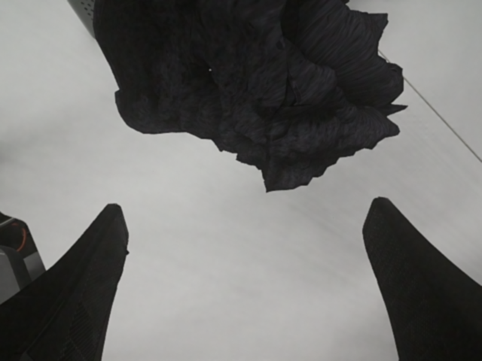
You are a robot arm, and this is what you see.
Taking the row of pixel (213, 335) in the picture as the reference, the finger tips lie above it.
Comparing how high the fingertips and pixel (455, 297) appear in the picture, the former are higher.
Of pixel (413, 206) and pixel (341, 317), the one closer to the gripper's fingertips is pixel (341, 317).
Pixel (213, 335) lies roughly 12.8 inches from the fingertips.
